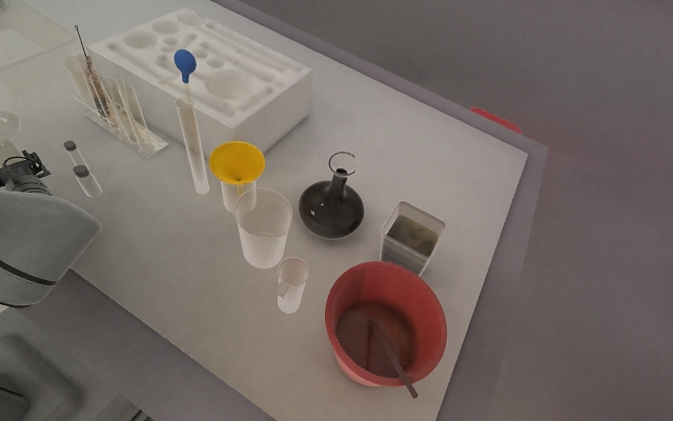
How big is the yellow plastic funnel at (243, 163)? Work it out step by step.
Actual span ~ 11.3 cm
Endpoints: (209, 163), (264, 163)
Span in pixels = 264 - 209 = 55 px
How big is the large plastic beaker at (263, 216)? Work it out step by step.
Actual span ~ 16.7 cm
Endpoints: (263, 188), (263, 268)
Span in pixels = 268 - 188 = 80 px
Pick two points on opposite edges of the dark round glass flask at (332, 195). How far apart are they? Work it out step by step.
Actual span ~ 13.7 cm
Endpoints: (298, 200), (357, 192)
Span in pixels = sqrt((357 - 298)**2 + (200 - 192)**2) = 60 px
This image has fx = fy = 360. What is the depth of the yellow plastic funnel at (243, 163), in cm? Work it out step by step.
Depth = focal length * actual span / span in pixels = 360 * 11.3 / 55 = 74.0 cm
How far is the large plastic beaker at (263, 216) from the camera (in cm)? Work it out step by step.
Depth = focal length * actual span / span in pixels = 360 * 16.7 / 80 = 75.2 cm
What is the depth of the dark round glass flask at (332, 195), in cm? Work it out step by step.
Depth = focal length * actual span / span in pixels = 360 * 13.7 / 60 = 82.2 cm
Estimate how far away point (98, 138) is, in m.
0.899
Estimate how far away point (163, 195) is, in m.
0.829
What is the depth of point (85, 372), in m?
0.981
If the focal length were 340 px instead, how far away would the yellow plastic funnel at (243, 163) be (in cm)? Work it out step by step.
Depth = focal length * actual span / span in pixels = 340 * 11.3 / 55 = 69.9 cm
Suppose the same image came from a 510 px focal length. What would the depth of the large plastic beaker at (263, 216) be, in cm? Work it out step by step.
Depth = focal length * actual span / span in pixels = 510 * 16.7 / 80 = 106.5 cm
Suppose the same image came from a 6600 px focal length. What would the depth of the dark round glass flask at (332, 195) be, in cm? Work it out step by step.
Depth = focal length * actual span / span in pixels = 6600 * 13.7 / 60 = 1507.0 cm
